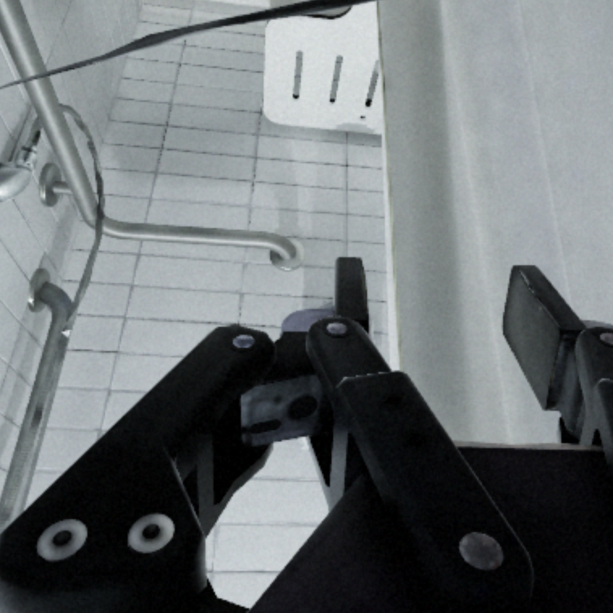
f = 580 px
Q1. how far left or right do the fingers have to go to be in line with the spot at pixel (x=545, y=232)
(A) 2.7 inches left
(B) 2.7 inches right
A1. (B) 2.7 inches right

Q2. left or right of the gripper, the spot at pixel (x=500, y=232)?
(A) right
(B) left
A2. (A) right

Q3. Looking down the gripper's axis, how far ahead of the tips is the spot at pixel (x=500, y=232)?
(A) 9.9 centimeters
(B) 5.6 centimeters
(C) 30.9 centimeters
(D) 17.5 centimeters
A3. (A) 9.9 centimeters

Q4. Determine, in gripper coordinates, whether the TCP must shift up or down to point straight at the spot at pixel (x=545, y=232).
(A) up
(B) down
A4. (B) down

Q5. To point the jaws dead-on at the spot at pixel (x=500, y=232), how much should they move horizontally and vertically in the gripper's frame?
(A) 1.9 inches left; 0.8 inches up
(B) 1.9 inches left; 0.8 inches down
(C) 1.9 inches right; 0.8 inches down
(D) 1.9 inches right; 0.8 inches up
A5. (C) 1.9 inches right; 0.8 inches down

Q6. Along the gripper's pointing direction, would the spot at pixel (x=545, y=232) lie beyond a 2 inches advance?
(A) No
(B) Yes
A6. (B) Yes

